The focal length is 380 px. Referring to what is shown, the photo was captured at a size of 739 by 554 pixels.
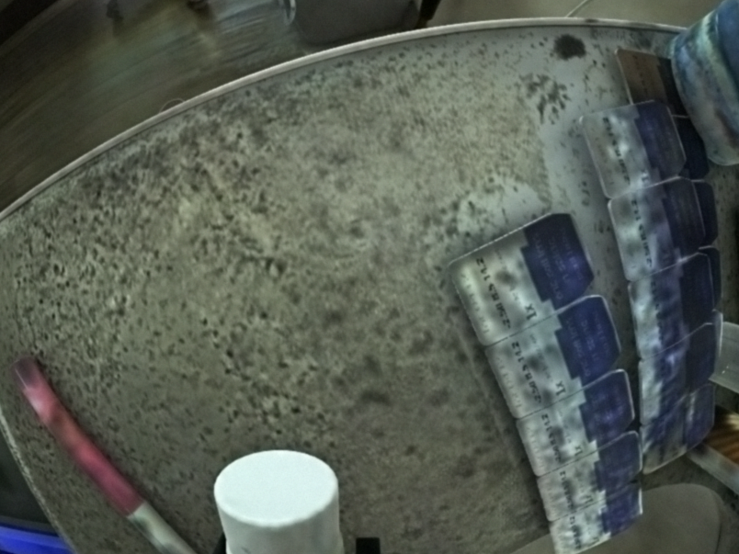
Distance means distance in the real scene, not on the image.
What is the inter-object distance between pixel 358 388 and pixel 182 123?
4.47 inches

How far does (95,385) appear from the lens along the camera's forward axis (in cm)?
12.1

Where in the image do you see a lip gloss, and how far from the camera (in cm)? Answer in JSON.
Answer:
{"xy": [141, 517], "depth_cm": 11.5}

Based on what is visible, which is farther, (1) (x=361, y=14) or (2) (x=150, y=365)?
(1) (x=361, y=14)

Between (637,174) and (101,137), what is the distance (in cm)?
133.0

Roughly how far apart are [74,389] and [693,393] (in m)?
0.263

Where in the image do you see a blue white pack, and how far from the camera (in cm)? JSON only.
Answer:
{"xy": [515, 285], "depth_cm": 11.3}

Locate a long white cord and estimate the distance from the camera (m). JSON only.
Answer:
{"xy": [577, 10], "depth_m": 0.271}

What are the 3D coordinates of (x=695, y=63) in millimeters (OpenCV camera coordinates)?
(140, -94, 102)

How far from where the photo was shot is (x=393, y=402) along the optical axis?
0.127 meters

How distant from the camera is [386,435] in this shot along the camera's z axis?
0.128 m

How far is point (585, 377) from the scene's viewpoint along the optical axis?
0.369 ft

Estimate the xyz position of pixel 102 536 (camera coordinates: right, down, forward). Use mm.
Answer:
(-135, 130, 125)

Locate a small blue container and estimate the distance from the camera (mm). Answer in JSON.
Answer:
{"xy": [734, 130], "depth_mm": 99}

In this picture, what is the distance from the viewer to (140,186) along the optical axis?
0.118 m

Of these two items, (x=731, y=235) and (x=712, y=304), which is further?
(x=731, y=235)

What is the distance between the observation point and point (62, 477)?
12.2 cm

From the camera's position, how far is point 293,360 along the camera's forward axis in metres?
0.124

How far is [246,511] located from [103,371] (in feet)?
0.328

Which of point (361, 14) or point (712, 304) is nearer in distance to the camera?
point (712, 304)

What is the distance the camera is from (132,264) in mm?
119
